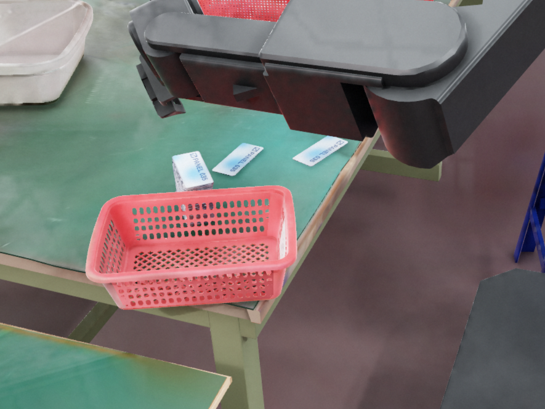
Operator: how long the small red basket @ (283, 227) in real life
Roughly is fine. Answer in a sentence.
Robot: The maximum extent of the small red basket @ (283, 227) is roughly 23 centimeters.
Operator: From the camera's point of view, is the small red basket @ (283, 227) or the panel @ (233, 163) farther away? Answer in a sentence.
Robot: In terms of distance to the camera, between the panel @ (233, 163) and the small red basket @ (283, 227) the larger belongs to the panel.
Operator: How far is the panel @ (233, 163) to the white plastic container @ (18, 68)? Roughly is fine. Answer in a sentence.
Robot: The panel @ (233, 163) and the white plastic container @ (18, 68) are 38 centimeters apart.
